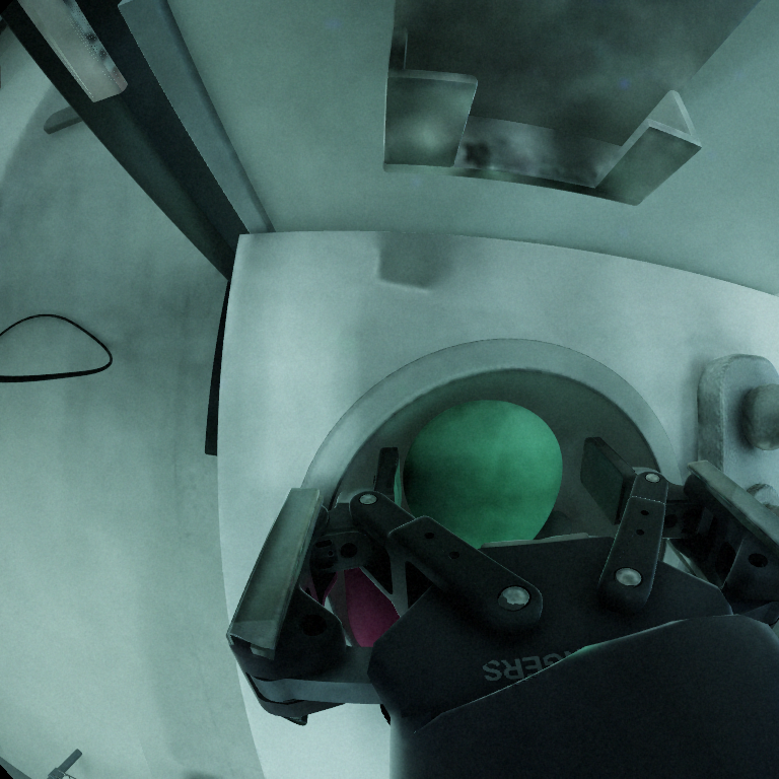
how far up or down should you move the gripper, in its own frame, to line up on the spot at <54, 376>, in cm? It's 1.6 centimetres up in the gripper's frame.
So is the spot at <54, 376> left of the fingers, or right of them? Left, that's it.
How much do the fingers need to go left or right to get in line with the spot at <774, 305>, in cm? 17.9 centimetres right, roughly.
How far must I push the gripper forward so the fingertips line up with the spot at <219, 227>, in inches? 9.9 inches from the fingertips.
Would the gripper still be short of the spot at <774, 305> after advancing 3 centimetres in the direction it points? No
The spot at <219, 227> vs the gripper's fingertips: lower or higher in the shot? In the shot, the spot at <219, 227> appears higher than the gripper's fingertips.
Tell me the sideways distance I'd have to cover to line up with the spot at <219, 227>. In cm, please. About 25.1 centimetres left.
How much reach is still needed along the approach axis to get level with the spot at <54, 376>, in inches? That'd be 3.7 inches.
